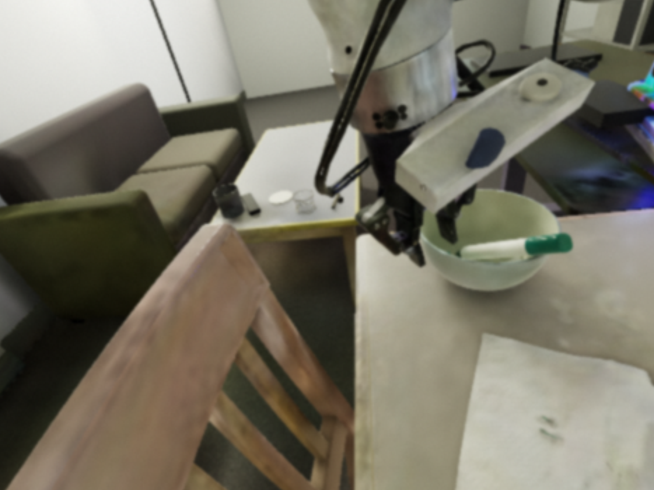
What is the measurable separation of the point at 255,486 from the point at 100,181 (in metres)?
1.49

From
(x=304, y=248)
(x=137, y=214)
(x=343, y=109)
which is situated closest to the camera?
(x=343, y=109)

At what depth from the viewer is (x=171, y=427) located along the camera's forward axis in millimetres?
261

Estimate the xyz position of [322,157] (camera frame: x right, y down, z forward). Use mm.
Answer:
(-3, -56, 220)

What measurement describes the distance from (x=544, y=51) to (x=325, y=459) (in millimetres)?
1515

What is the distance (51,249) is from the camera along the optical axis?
130.8 cm

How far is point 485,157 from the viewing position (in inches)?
7.57

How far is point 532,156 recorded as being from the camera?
2.341 feet

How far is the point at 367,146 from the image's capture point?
0.29 meters

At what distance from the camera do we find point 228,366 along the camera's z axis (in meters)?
0.34

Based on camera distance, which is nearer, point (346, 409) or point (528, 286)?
point (528, 286)

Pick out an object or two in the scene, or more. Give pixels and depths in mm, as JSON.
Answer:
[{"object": "white marker", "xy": [482, 249], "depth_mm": 402}, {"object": "dark cylinder", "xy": [223, 193], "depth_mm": 1303}, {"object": "chair", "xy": [210, 282], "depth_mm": 336}]

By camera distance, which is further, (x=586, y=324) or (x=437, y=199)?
(x=586, y=324)

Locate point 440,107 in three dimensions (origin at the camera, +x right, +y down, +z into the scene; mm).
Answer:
(80, -98, 244)

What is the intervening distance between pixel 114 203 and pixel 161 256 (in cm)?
25.7

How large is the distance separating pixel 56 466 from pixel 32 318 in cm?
180.9

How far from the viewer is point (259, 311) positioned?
403 millimetres

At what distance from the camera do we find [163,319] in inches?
10.90
